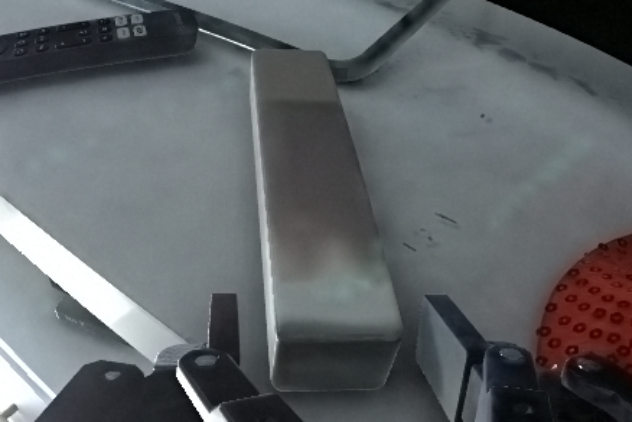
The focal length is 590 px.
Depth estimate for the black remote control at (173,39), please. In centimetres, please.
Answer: ~28.5 cm
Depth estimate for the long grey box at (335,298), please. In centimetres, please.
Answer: ~15.7 cm
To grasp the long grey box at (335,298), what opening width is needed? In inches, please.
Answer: ~1.4 in
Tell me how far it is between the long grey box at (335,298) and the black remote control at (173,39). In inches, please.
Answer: ~7.4 in
